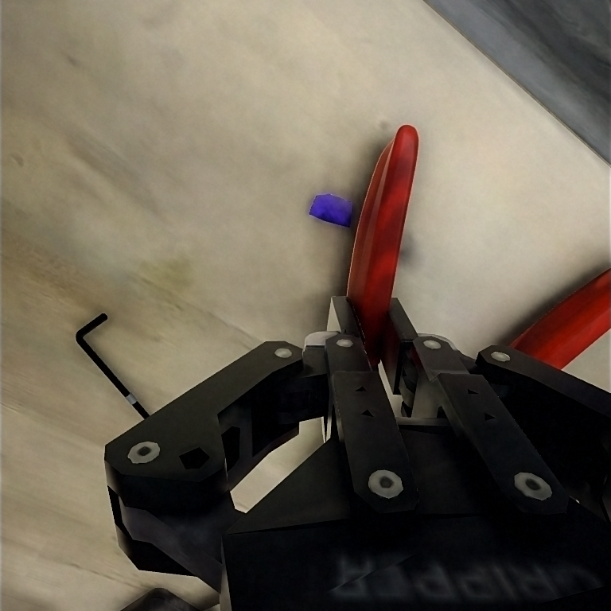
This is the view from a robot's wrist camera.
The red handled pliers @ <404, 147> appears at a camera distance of 13.3 cm.
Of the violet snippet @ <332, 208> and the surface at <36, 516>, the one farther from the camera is the surface at <36, 516>.
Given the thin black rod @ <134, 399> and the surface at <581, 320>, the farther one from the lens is the thin black rod @ <134, 399>.
